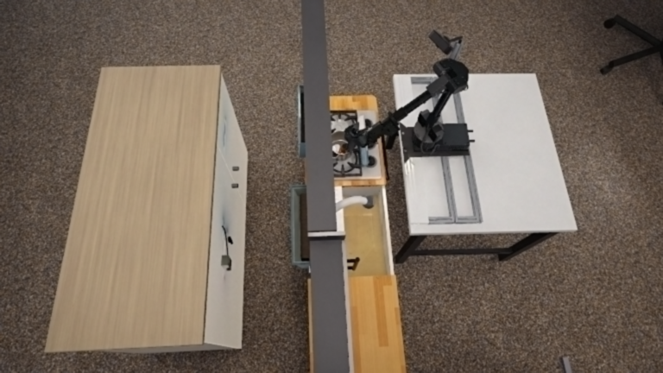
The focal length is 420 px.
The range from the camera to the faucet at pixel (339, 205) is 1.22 m.
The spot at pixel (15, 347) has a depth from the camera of 1.74 m.
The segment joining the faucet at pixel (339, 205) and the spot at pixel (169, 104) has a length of 0.69 m.
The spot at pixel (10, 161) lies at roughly 2.06 m from the camera.
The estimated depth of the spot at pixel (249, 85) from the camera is 2.28 m.
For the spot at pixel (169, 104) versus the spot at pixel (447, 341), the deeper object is the spot at pixel (447, 341).
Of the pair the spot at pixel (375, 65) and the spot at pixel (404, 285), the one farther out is the spot at pixel (375, 65).
